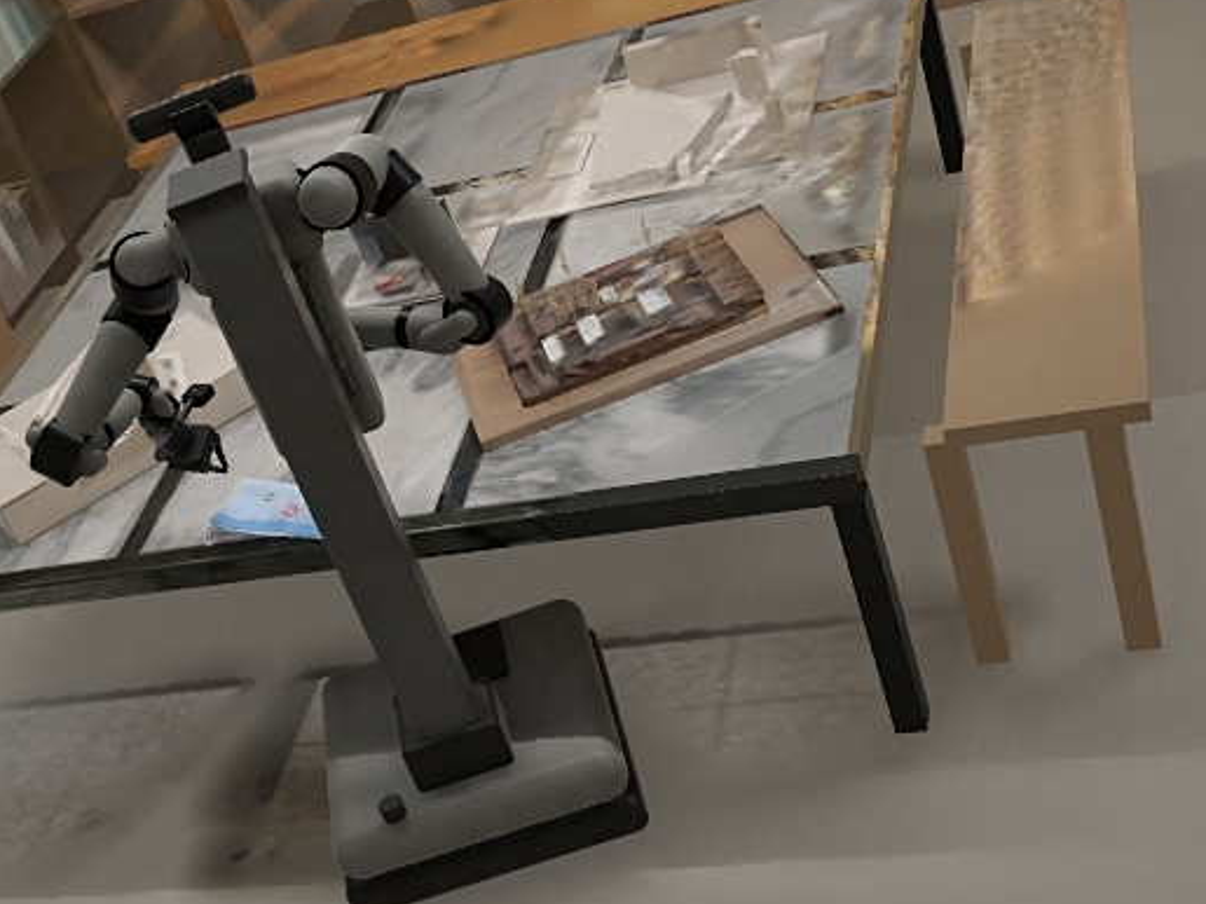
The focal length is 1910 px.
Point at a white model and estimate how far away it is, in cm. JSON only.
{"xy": [666, 125], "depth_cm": 373.6}
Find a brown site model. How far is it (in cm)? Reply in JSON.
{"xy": [743, 270], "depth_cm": 316.0}
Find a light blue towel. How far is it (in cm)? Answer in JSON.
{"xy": [242, 507], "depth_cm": 321.3}
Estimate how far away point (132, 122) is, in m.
2.571
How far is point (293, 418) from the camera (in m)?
2.616
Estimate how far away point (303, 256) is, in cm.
264.4
